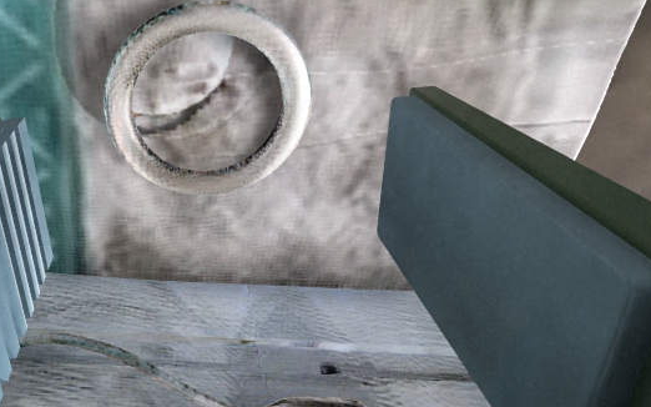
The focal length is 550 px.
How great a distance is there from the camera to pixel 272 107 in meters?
0.106

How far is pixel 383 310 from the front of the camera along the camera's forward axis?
137 mm

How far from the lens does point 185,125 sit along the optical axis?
0.103 meters

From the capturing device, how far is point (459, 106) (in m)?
0.076

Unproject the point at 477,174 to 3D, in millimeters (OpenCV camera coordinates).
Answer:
(14, -3, 62)

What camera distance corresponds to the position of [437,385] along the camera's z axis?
0.121m

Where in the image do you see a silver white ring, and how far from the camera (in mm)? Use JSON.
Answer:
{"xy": [286, 134], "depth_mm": 106}

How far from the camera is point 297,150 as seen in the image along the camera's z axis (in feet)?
0.369

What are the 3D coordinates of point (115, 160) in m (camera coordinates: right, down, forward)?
(-0.043, -0.009, 0.102)

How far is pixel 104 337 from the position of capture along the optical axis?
107mm

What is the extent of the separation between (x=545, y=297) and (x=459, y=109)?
0.097 feet

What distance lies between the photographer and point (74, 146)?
98 mm
